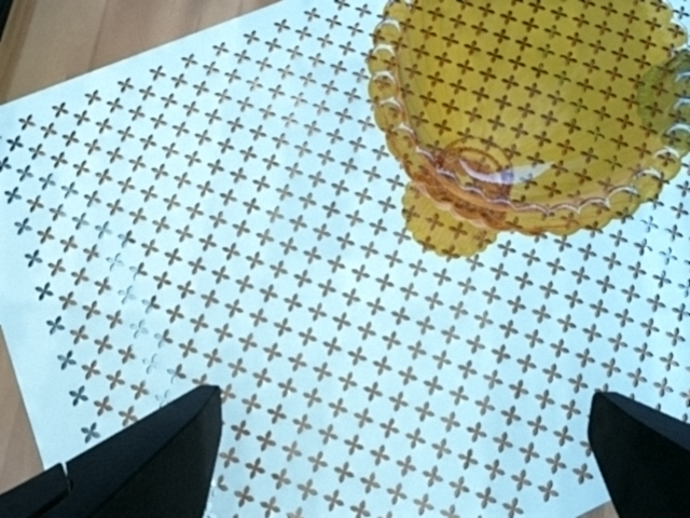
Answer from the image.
The actual distance between the white perforated metal shelf seen at <49, 379> and the spot at pixel <650, 239> is close to 0.22 m.
The spot at pixel <451, 291> is farther from the camera than the spot at pixel <79, 466> by 0.13 m.
Taking depth into account, the spot at pixel <134, 249> and the spot at pixel <250, 0> are 0.25 m apart.
The spot at pixel <134, 249> has a depth from the camera of 0.21 m.
